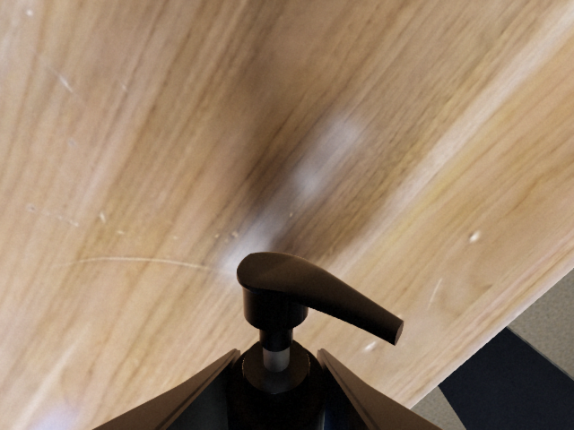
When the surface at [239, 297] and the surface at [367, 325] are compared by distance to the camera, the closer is the surface at [367, 325].
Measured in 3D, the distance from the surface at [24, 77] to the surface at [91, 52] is 4 centimeters.
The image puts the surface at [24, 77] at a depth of 11 centimeters.
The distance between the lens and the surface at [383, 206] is 13 centimeters.
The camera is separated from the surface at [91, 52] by 11 centimeters.
